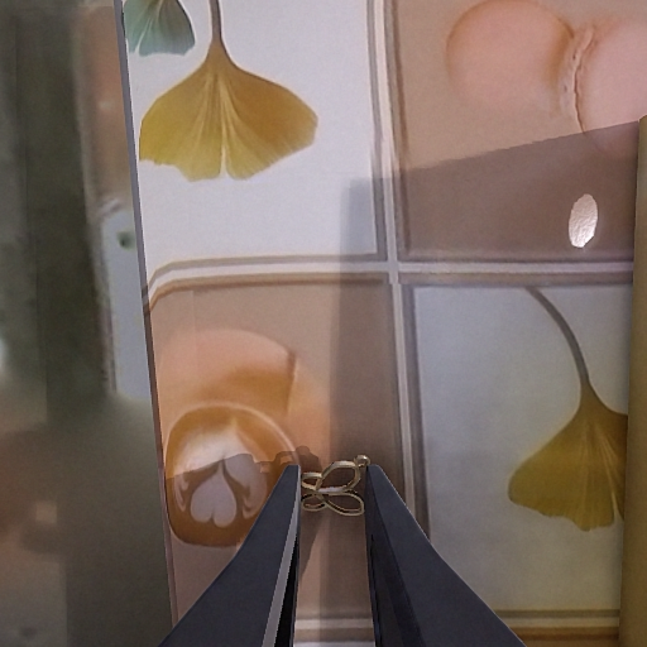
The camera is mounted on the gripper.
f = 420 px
Out of the gold openwork butterfly charm at (334, 492) and point (418, 574), which one is the farther away? -> The gold openwork butterfly charm at (334, 492).
how far apart the gold openwork butterfly charm at (334, 492) and point (418, 574)
(in metres) -> Straight line: 0.044 metres.
dist point (645, 123) to point (382, 542), in metres? -> Just about 0.134 metres.
What depth would a depth sensor at the camera report for point (632, 598), in metres? -> 0.118 metres from the camera.
quick q: point (633, 556) farther from cam than point (382, 542)? -> Yes
Find the depth of point (284, 580). (in metres) -> About 0.073 metres from the camera.
